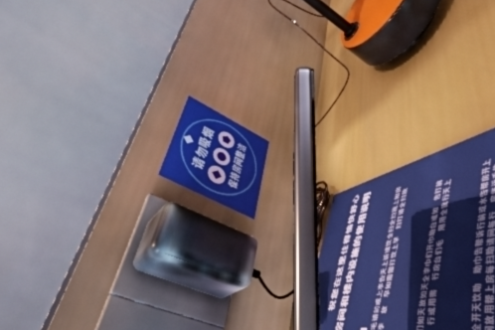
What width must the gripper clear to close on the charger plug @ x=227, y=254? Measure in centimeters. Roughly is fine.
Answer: 5
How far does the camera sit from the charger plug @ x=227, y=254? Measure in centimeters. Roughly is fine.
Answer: 28
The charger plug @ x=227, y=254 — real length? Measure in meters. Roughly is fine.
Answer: 0.09
